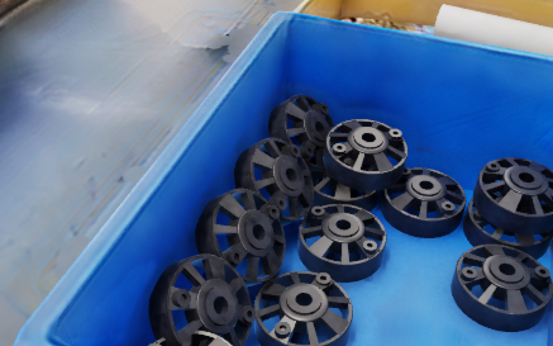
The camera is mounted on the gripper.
1. Going by depth from the camera, is the point at (416, 4) the nearer one relative to the end cap @ (311, 298)? (Y/N)
N
2. What distance is the point at (323, 197) from the camera at?
574 millimetres, roughly.
3. Guess how far the point at (533, 114) is from the lens.
About 555 millimetres.
4. distance camera the point at (435, 6)
803 millimetres.
5. Where along the depth axis is the point at (403, 246), counting from the camera?
556 millimetres or so.
6. Now find how far the point at (403, 246) is from the end cap @ (311, 298).
I'd say 123 millimetres.
7. Find the depth of the point at (437, 74).
Maybe 562 millimetres.
8. From the point at (441, 290), how far is the point at (533, 114)?
About 174 millimetres.
